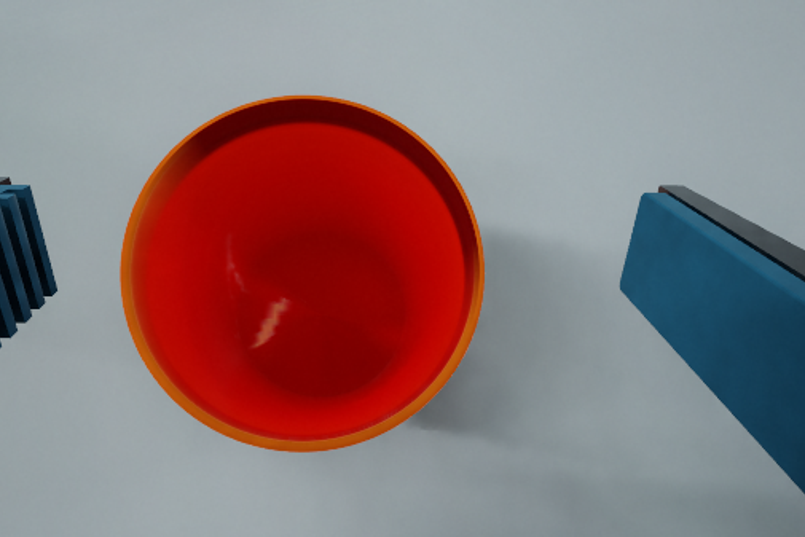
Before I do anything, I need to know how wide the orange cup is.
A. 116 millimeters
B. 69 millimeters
B. 69 millimeters
